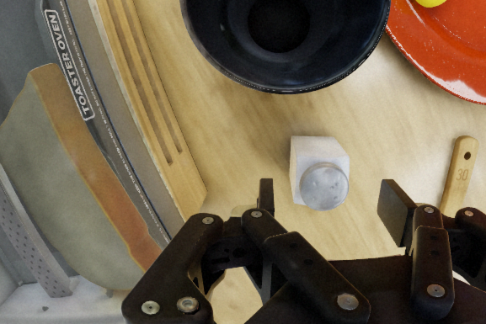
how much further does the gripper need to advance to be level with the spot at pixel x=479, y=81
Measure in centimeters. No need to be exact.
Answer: Looks like 6 cm.
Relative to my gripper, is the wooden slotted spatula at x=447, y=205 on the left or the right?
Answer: From what I can see, right.
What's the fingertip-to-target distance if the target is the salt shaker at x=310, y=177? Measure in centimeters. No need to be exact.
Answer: That's about 2 cm.
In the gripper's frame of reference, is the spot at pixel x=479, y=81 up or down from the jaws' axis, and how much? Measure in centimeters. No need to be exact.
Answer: In gripper coordinates, the vertical correction needed to align with the spot at pixel x=479, y=81 is 6 cm up.
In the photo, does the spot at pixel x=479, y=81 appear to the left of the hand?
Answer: nope
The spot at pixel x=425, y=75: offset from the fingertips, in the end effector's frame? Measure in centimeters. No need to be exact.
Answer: It's 9 cm to the right, 6 cm up and 6 cm forward.
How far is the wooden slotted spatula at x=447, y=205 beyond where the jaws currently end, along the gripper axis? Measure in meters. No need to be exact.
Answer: Around 0.07 m forward.
